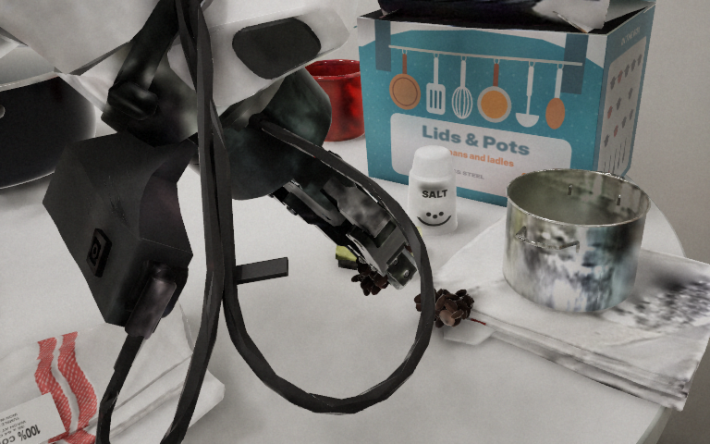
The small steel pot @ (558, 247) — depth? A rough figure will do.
The distance from the camera to the small steel pot @ (558, 247) is 0.39 metres.

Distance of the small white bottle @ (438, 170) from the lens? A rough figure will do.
From the viewpoint of this photo, the small white bottle @ (438, 170) is 0.54 metres away.

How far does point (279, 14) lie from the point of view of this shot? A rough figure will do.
The distance from the camera to point (279, 14) comes out to 0.23 metres.

